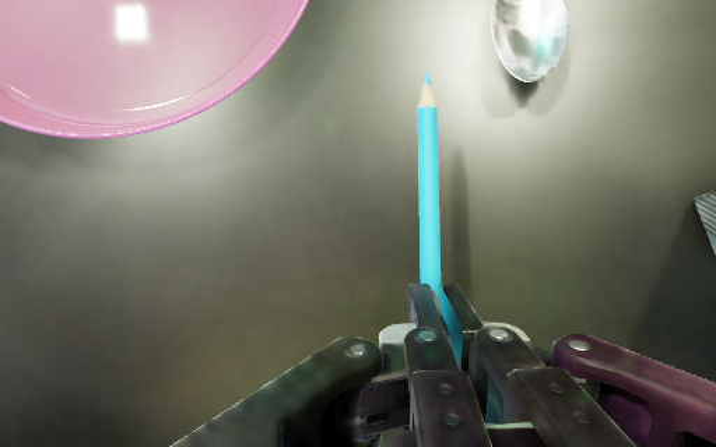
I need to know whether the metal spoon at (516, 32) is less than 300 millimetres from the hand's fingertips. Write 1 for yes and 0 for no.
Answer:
1
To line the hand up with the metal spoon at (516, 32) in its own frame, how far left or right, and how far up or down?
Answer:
right by 48 millimetres, up by 103 millimetres
